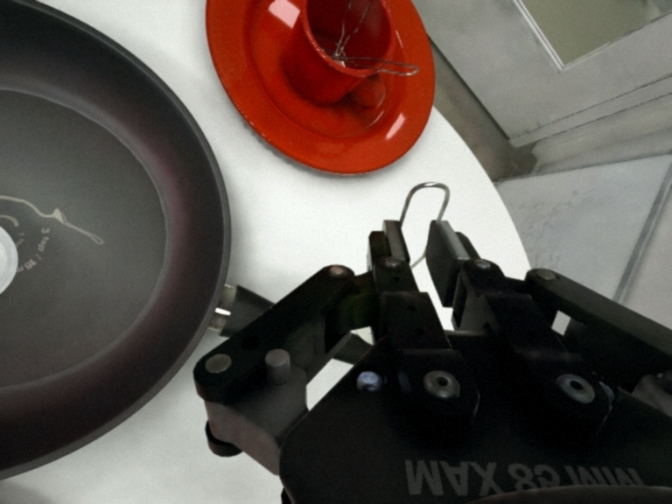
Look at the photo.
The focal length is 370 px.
Which one is closer to the lens, the spot at pixel 93,301 or the spot at pixel 356,196, in this image?
[1] the spot at pixel 93,301
[2] the spot at pixel 356,196
1
Depth estimate for the spot at pixel 622,357, please.
[1] 0.047 m
[2] 0.097 m
2
need distance the spot at pixel 571,192 to the spot at pixel 356,196
[1] 0.561 m
[2] 1.104 m
2
Give me the range from the camera to the spot at pixel 184,432.
[1] 0.326 m
[2] 0.172 m
[3] 0.091 m
[4] 0.617 m
1
How far off is the spot at pixel 252,486 from whoever took this picture?
[1] 0.669 m
[2] 1.288 m
[3] 2.477 m
[4] 0.348 m
4
Depth to the spot at pixel 571,192, please.
[1] 0.556 m
[2] 2.663 m
[3] 1.217 m
[4] 5.827 m
3
Judging from the image, how far is the spot at pixel 252,486 from the spot at pixel 93,301?
[1] 0.050 m
[2] 0.220 m
[3] 0.105 m
2
